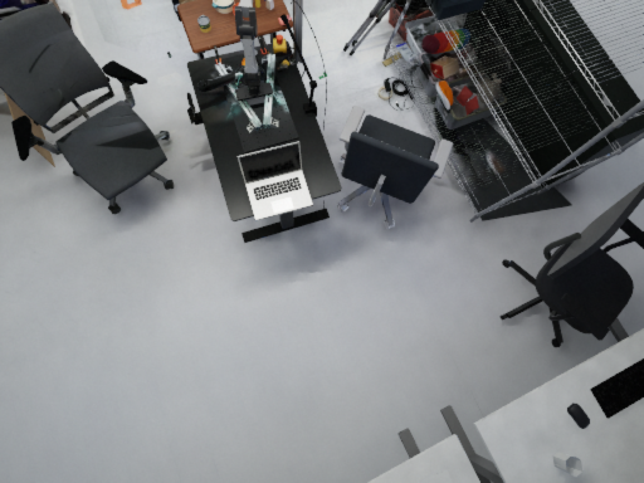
Quick check: width of the laptop? No need to be exact. approx. 0.3m
Roughly how far is the laptop seen at (284, 193) from the chair seen at (40, 62) in the actual scene? No need to be exact. approx. 1.4m
